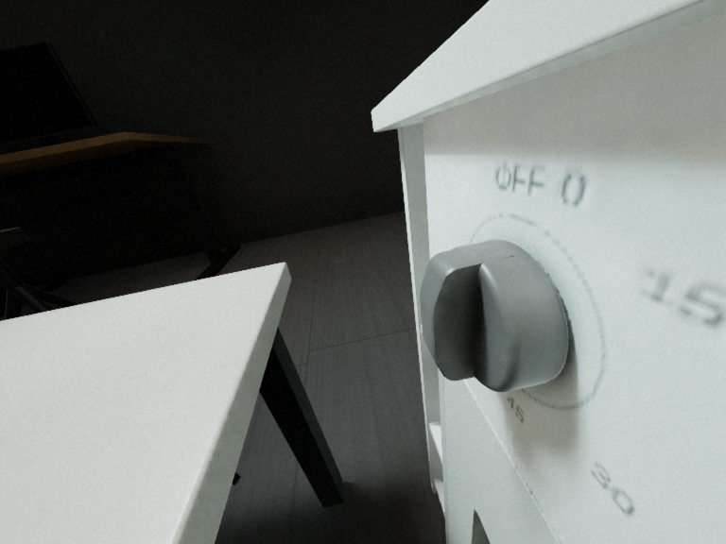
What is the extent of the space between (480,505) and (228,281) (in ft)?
0.900

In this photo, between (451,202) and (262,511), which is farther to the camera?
(262,511)

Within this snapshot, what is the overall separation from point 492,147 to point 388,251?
128.3 cm

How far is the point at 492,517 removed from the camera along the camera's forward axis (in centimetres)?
12.4

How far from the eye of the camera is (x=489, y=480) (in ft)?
0.385

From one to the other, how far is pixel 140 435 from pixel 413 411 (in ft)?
1.746

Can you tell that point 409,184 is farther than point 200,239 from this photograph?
No

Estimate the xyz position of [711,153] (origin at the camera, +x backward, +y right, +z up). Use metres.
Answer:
(-0.028, 0.039, 0.013)

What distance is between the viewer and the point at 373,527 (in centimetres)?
39.4

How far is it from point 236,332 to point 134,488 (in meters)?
0.092

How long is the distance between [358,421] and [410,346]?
0.830 feet

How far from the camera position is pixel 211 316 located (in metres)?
0.208

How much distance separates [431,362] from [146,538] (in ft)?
0.801

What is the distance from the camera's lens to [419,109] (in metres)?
0.082

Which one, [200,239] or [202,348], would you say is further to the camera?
[200,239]

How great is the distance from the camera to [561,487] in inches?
2.58

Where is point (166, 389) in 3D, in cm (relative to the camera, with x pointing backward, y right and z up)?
(-14.4, -11.4, -6.8)

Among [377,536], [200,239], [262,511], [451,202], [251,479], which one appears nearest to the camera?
[451,202]

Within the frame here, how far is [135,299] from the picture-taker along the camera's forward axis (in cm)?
26.7

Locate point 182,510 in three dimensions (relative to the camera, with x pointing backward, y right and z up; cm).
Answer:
(-9.0, -6.6, -8.7)

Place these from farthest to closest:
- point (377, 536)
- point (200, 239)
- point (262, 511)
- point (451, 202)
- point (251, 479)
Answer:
point (200, 239)
point (251, 479)
point (262, 511)
point (377, 536)
point (451, 202)

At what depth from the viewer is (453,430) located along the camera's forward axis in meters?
0.164

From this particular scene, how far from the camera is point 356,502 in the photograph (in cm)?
42.4
